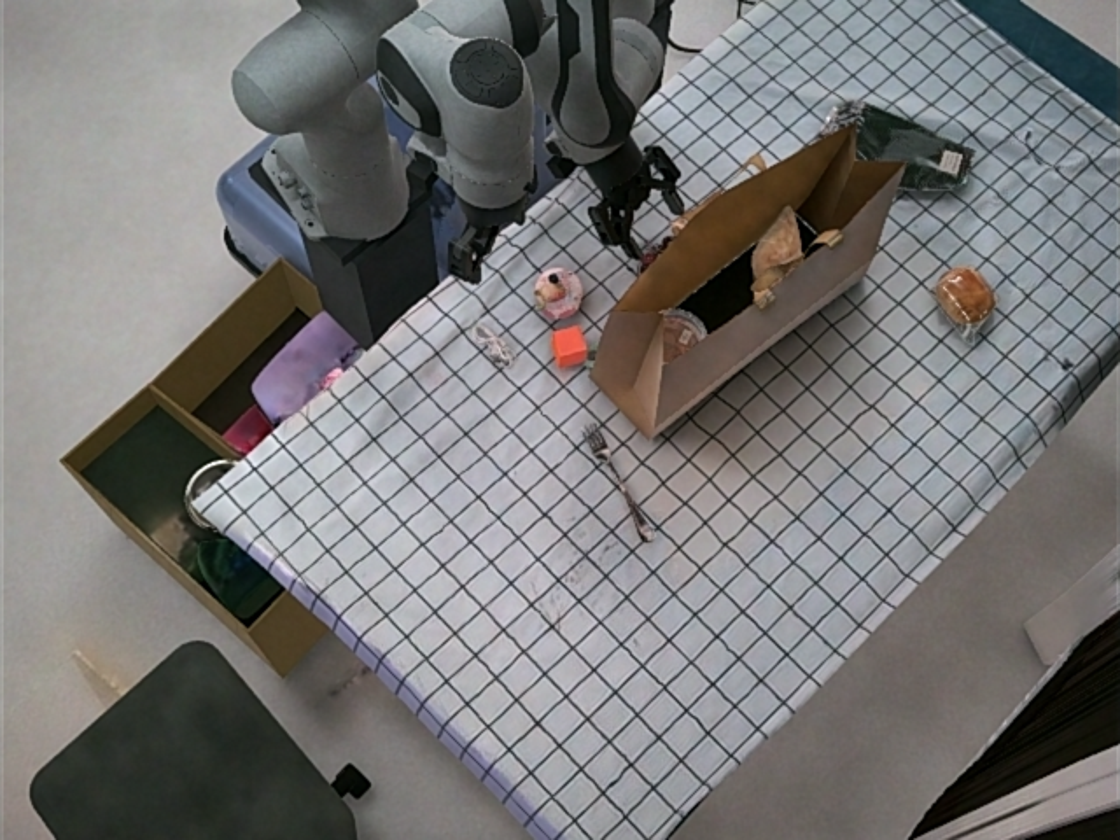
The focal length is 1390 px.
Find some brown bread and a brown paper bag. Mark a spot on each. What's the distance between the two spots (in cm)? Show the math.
Brown bread: pixel (973, 293), depth: about 190.0 cm
Brown paper bag: pixel (854, 226), depth: about 173.2 cm
Difference across the image: about 20.9 cm
Depth difference = 190.0 - 173.2 = 16.8 cm
Distance = sqrt(difference across the image^2 + depth difference^2) = sqrt(20.9^2 + 16.8^2) = 26.8 cm
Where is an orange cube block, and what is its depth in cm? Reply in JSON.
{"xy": [567, 345], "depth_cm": 186.9}
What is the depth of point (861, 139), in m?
2.002
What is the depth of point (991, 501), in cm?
184.6
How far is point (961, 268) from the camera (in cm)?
192.4
